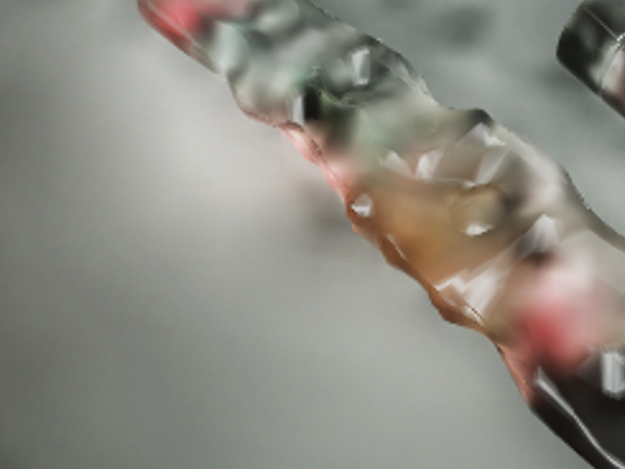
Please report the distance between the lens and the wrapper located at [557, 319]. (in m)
0.11 metres.

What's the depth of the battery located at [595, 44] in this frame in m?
0.13 metres.

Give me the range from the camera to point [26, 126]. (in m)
0.14 metres.

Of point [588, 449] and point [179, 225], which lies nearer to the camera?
Point [588, 449].

